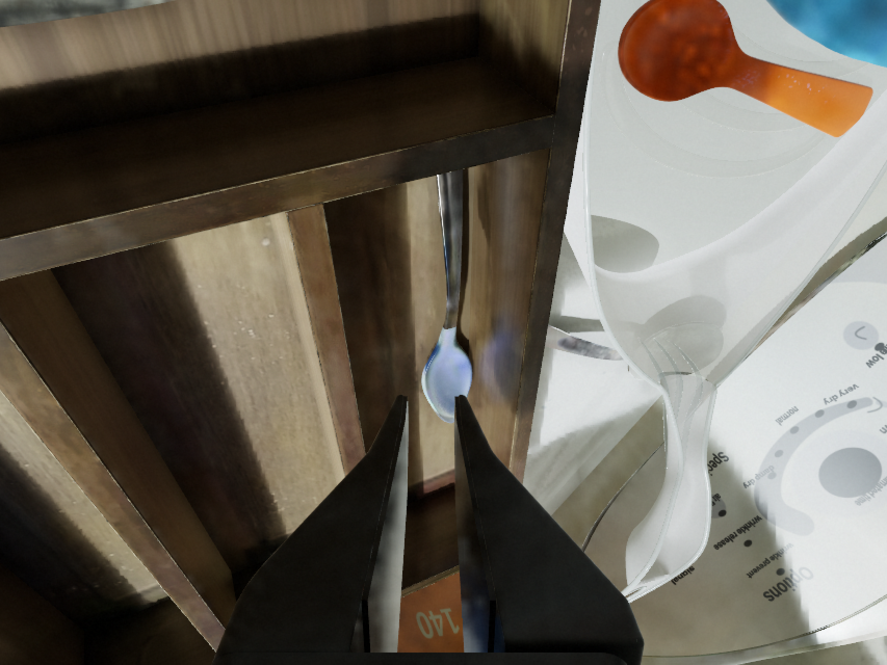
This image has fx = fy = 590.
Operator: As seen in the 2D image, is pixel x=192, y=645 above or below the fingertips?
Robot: In the 2D image, pixel x=192, y=645 is below the fingertips.
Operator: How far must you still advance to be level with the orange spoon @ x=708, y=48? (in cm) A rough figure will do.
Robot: 9 cm along the approach axis.
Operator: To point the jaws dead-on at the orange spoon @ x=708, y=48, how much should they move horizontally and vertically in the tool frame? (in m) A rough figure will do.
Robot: It's 0.10 m to the right and 0.10 m up.
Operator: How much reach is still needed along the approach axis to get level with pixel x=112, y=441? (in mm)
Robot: Close to 9 mm.
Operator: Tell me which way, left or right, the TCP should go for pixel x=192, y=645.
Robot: Left, that's it.
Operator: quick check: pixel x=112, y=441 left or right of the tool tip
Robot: Left.
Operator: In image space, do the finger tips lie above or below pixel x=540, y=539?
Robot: The finger tips appear above pixel x=540, y=539 in the picture.
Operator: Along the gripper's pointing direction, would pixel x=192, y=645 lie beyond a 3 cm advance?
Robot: yes
